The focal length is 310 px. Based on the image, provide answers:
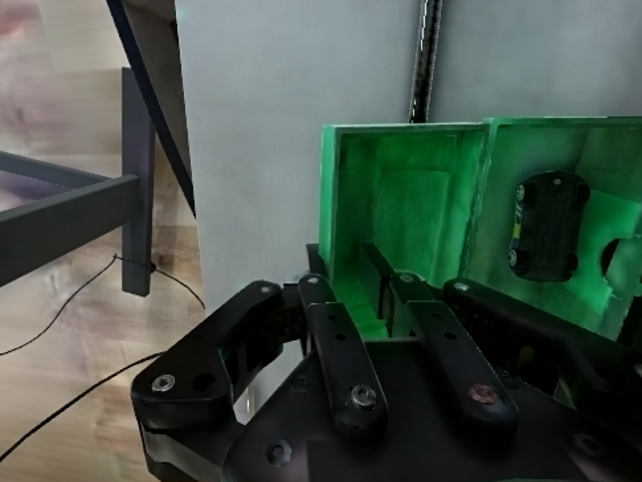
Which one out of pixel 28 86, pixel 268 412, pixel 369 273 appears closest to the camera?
pixel 268 412

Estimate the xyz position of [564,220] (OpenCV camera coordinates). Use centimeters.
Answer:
(14.0, -1.4, 20.0)

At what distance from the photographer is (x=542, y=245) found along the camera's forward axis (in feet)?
0.672

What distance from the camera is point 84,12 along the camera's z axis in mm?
705

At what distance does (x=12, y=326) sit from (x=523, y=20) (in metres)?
1.750

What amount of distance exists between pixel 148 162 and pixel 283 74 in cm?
69.2

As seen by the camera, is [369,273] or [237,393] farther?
[369,273]

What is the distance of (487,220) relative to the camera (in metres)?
0.221

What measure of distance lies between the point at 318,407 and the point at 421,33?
0.195m

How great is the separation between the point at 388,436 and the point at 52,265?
1.375 meters

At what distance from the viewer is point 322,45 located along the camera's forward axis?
0.188 metres

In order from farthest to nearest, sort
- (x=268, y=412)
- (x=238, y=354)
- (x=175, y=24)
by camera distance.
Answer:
1. (x=175, y=24)
2. (x=238, y=354)
3. (x=268, y=412)

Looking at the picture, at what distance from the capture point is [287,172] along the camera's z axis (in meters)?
0.222

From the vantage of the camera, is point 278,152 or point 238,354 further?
point 278,152

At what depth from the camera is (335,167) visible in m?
0.123

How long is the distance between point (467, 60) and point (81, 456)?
2.059 meters

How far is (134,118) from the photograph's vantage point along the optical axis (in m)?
0.695

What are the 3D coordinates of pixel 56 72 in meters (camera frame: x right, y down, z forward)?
(-0.759, -0.483, 0.768)

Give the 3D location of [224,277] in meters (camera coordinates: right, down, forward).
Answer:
(-0.084, 0.030, 0.261)

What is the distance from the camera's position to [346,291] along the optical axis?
19.3 centimetres

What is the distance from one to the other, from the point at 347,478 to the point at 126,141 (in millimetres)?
880

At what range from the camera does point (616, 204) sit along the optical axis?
0.177 meters
